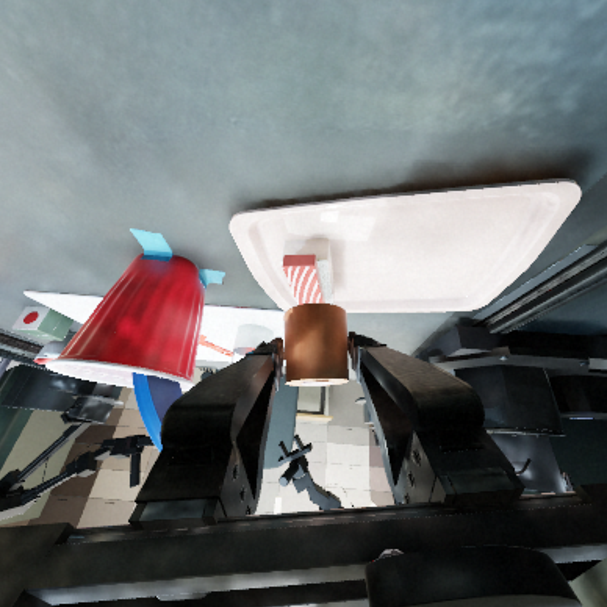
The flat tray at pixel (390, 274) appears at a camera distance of 22 centimetres.
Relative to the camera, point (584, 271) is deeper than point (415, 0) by 9 centimetres.
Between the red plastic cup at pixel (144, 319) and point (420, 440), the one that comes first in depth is point (420, 440).
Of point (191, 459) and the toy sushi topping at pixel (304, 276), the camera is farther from the toy sushi topping at pixel (304, 276).
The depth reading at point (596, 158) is 12 centimetres.
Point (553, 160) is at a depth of 13 centimetres.
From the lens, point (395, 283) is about 23 centimetres away.
